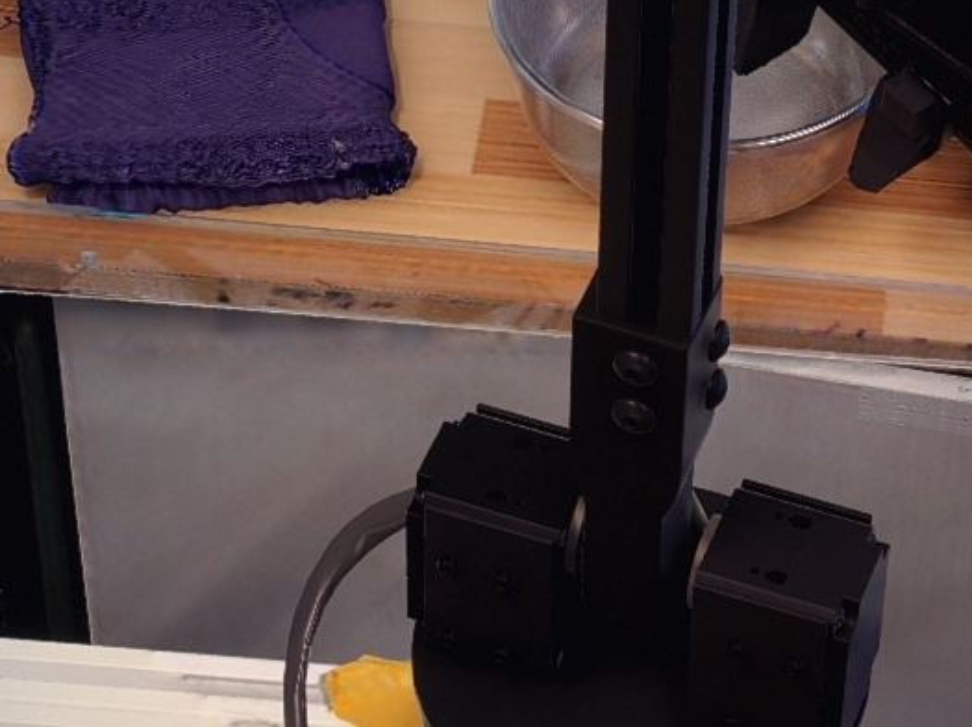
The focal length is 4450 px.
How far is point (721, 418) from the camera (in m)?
1.188
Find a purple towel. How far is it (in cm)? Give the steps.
Position in the image: (150, 50)
Endpoints: (30, 81), (386, 51)
Span in the image = sqrt((386 - 30)**2 + (81 - 51)**2) = 357 px
Real span ~ 9.8 cm
Depth = focal length * real span / span in the image = 4450 * 9.8 / 357 = 122.2 cm
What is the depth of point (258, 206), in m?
1.196
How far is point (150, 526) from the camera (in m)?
1.275
